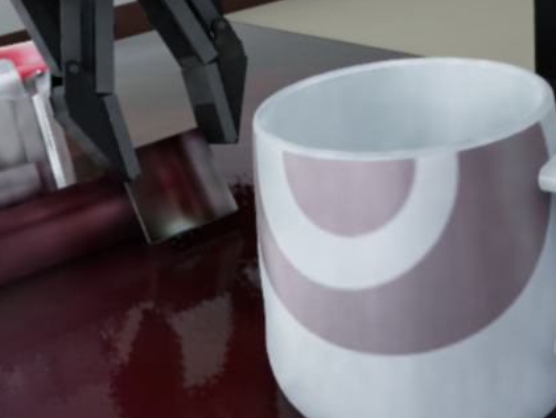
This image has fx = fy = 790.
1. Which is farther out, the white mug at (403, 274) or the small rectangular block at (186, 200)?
Looks like the small rectangular block.
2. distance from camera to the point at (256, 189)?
Its depth is about 9.1 inches.
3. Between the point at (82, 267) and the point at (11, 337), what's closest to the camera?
It's the point at (11, 337).
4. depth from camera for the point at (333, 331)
Looks like 8.5 inches.
